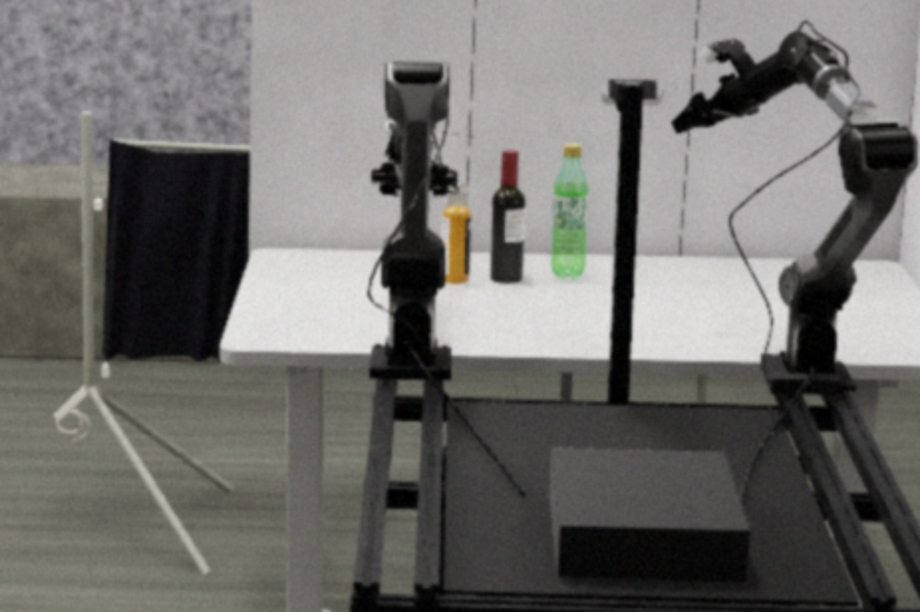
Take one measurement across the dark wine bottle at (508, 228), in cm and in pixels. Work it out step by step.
Physical size: about 24.1 cm
Edges: (508, 149), (508, 283)
Size in the image = 283 - 149 = 134 px
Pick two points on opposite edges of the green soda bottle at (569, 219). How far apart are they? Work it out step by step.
Physical size: about 23.8 cm
Edges: (568, 275), (572, 143)
Size in the image = sqrt((572 - 568)^2 + (275 - 143)^2) = 132 px
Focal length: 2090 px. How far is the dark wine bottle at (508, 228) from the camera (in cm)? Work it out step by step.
Distance = focal length * physical size / size in the image = 2090 * 24.1 / 134 = 375.9 cm
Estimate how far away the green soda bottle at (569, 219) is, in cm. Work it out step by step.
Distance = focal length * physical size / size in the image = 2090 * 23.8 / 132 = 376.8 cm
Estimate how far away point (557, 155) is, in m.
3.837
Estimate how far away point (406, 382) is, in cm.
543.6
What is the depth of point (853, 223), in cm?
298.7
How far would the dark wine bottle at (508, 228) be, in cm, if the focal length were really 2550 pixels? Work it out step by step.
Distance = focal length * physical size / size in the image = 2550 * 24.1 / 134 = 458.6 cm
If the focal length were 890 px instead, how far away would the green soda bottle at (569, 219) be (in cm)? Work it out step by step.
Distance = focal length * physical size / size in the image = 890 * 23.8 / 132 = 160.5 cm
